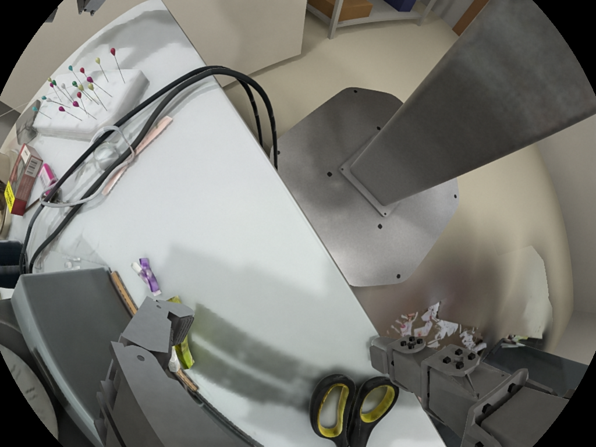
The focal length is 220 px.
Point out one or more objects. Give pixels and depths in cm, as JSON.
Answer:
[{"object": "peach fabric strip", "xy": [152, 133], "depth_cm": 16.1}, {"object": "black power cords", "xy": [272, 121], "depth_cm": 24.8}, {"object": "white block pincushion", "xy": [91, 107], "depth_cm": 14.0}]

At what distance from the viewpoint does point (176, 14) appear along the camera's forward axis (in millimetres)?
436

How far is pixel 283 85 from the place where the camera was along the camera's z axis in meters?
1.016

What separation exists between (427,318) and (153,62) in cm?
131.2

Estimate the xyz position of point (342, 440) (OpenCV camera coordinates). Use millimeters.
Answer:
(41, 202, 135)

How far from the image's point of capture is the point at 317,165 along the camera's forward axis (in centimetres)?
55.8

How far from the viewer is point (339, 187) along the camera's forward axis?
21.88 inches

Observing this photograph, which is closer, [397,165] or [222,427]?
[222,427]

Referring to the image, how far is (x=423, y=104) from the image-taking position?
23.0 cm

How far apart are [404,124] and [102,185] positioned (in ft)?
1.252

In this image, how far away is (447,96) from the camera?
7.52 inches

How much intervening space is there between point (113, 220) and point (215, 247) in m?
0.106

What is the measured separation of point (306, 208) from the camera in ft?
1.785

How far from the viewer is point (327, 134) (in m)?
0.570

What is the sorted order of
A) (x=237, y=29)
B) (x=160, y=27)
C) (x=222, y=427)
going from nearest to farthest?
1. (x=222, y=427)
2. (x=160, y=27)
3. (x=237, y=29)

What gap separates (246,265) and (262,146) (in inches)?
10.37

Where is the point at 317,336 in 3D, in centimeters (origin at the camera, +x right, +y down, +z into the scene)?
(1.5, 8.7, 15.7)

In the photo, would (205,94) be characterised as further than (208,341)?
Yes
